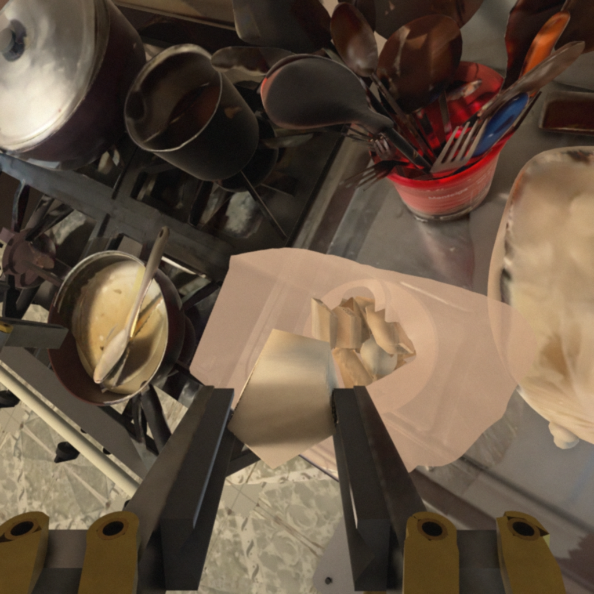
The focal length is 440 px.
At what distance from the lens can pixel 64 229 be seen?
37.83 inches

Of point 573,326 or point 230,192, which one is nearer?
point 573,326

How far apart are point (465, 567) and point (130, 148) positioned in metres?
0.995

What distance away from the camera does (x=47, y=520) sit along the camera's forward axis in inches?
3.59

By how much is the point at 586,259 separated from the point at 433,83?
0.181m

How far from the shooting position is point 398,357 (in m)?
0.417

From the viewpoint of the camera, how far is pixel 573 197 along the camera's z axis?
1.050 ft

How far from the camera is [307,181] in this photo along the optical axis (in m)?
0.762

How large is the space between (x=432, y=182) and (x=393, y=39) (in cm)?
10.6

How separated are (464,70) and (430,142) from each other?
67mm

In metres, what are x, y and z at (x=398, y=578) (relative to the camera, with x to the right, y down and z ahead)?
(0.021, 0.059, 0.091)

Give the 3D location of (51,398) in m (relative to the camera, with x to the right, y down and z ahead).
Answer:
(-0.419, 0.173, 0.749)

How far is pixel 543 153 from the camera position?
1.208ft

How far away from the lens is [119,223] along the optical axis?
2.490 feet

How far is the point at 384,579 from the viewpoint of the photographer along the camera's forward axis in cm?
10.3

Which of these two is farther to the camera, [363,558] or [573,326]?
[573,326]

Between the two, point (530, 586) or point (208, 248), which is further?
point (208, 248)
